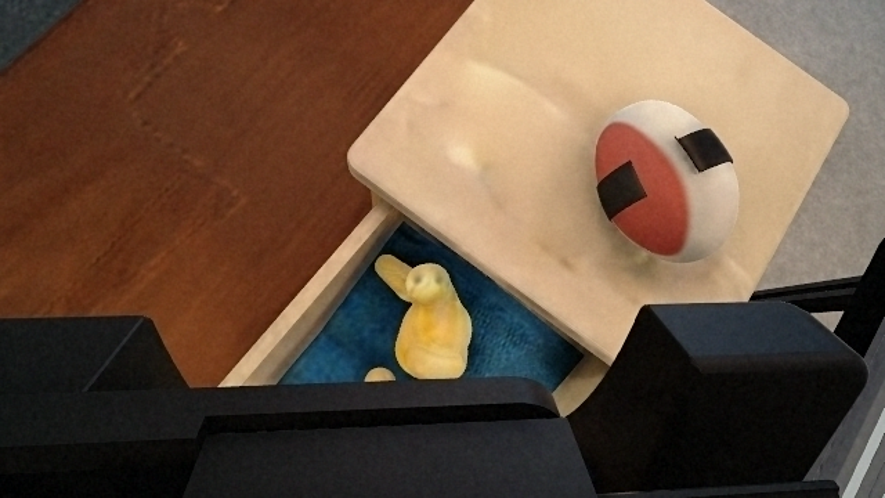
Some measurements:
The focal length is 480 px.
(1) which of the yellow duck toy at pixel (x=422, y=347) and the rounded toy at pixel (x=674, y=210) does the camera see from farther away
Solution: the yellow duck toy
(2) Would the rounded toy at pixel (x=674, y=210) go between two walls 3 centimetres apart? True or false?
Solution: false
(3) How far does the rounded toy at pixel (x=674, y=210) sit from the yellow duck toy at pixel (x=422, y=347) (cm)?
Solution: about 10.1 centimetres
